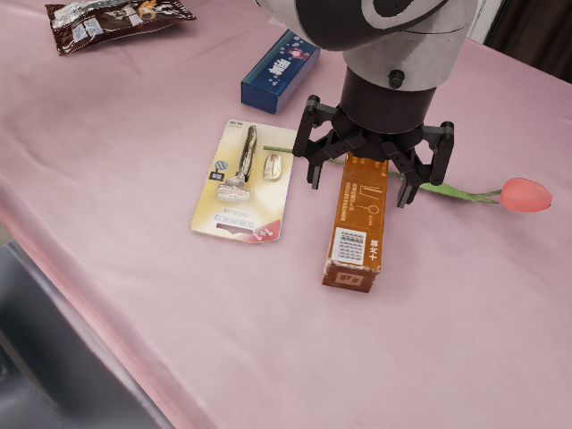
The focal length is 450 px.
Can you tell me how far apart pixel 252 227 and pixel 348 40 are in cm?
28.1

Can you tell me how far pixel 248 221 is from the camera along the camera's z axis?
494mm

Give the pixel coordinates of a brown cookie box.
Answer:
(357, 256)

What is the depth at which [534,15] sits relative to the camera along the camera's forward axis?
890 millimetres

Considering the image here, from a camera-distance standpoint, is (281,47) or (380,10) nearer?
(380,10)

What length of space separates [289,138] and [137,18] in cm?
31.9

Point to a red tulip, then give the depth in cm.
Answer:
[517,195], 47.2 cm

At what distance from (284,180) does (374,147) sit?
0.14 metres

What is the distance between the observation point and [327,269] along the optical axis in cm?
42.3

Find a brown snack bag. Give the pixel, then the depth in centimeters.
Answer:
(130, 20), 68.0 centimeters

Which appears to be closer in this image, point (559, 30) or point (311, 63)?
point (311, 63)

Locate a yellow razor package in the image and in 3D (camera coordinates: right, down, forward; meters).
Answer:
[260,190], at (-0.030, -0.028, 0.523)

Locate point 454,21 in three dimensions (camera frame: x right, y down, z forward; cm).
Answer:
(11.0, -12.7, 29.5)

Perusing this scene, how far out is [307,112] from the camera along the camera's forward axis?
40.4cm

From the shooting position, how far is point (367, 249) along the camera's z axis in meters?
0.42

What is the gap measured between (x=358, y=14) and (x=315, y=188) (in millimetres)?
267

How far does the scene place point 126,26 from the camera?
67.8 cm

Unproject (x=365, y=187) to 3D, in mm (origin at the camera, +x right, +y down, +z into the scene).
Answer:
(82, -28, 469)

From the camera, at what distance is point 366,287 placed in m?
0.44

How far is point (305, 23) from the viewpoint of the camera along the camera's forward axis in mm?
229

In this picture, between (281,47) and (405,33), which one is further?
(281,47)
